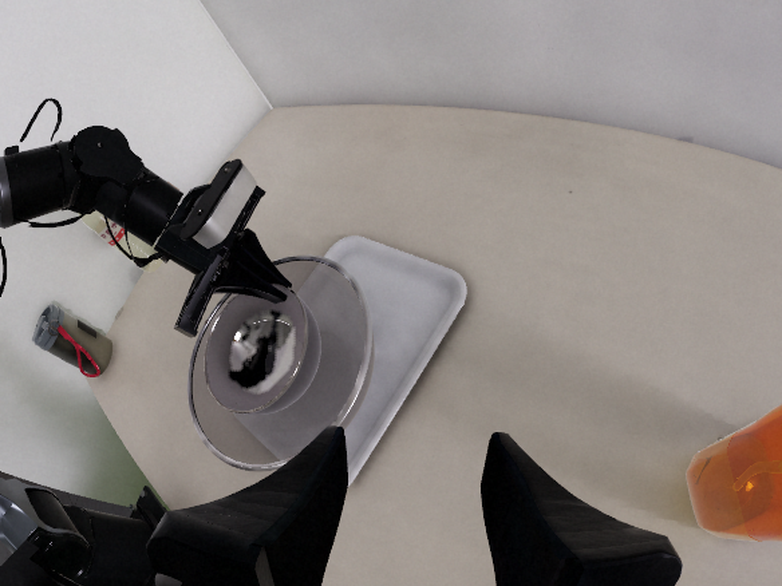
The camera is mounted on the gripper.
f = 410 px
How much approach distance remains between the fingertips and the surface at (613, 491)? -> 136 millimeters.
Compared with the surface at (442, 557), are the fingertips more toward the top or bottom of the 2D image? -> Top.
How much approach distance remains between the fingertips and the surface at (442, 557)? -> 135 millimeters.
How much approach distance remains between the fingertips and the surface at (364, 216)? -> 431 millimeters.
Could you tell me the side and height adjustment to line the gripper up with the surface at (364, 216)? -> Left 81 millimeters; up 52 millimeters.
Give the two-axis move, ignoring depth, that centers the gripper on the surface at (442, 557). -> Right 15 millimeters; down 209 millimeters.
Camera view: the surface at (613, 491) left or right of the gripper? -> Right.
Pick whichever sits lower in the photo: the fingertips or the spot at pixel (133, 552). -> The spot at pixel (133, 552).
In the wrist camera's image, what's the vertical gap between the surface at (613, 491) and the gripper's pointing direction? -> Down 146 millimeters.
